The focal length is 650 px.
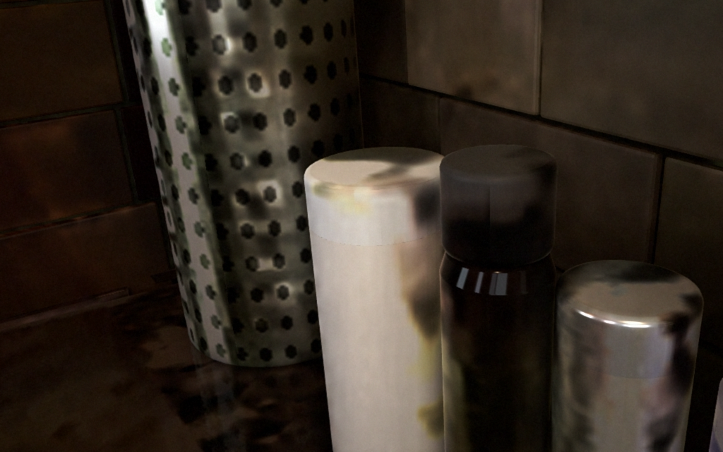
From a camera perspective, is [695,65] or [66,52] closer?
[695,65]

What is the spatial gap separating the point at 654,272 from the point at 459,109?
0.395 feet

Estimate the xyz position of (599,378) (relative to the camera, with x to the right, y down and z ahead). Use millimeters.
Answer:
(48, 31, 132)

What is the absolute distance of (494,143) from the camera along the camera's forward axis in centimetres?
23.2

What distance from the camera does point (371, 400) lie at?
7.12 inches

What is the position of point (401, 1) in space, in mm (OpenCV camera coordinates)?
(16, -92, 266)

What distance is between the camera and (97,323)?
0.300 metres

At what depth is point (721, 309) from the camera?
16.5 cm

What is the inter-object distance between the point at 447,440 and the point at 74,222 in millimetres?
217

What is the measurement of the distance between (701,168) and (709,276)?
0.028 metres

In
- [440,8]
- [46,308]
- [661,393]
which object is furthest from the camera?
[46,308]

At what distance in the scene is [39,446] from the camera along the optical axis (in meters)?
0.222

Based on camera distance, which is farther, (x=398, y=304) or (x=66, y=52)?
(x=66, y=52)

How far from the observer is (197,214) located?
0.776ft

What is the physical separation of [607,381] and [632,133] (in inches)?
2.96

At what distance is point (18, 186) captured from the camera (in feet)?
0.962

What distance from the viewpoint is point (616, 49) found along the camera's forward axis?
17.4cm

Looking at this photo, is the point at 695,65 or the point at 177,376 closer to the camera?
the point at 695,65

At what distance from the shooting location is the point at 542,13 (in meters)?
0.198

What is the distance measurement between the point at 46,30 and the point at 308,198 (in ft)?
0.593

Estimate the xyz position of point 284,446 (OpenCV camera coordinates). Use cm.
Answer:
(-2.5, 7.2, 21.3)

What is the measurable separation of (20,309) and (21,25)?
0.426 feet

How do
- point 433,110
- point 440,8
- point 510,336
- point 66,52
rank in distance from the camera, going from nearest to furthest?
point 510,336 → point 440,8 → point 433,110 → point 66,52
